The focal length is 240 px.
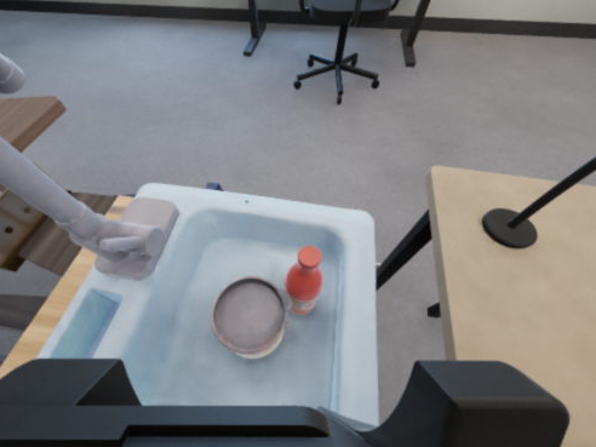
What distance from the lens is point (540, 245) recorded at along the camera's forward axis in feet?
1.288

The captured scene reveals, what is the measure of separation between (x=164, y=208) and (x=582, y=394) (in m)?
0.497

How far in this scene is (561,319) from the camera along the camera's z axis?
0.328 metres

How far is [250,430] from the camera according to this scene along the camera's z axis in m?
0.030

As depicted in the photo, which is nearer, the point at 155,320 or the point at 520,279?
the point at 155,320

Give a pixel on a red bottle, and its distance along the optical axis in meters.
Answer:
(307, 287), 0.188 meters

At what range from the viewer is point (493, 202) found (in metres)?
0.437

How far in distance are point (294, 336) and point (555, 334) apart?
1.078 ft

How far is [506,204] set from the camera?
17.21 inches

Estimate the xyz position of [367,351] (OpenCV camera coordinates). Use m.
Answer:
(0.051, 0.102, 0.183)

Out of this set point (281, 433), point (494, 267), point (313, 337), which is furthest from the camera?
point (494, 267)

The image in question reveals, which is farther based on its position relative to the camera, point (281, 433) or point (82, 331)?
point (82, 331)

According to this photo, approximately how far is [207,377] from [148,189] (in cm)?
21.4

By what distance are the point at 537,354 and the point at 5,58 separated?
555mm

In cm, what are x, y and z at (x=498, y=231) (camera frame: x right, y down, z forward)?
(29.4, 1.8, 38.9)

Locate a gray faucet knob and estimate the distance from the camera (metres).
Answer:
(105, 246), 0.135 metres

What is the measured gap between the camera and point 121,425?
2.8 cm

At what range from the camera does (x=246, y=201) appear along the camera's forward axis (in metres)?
0.260

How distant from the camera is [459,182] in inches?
18.16
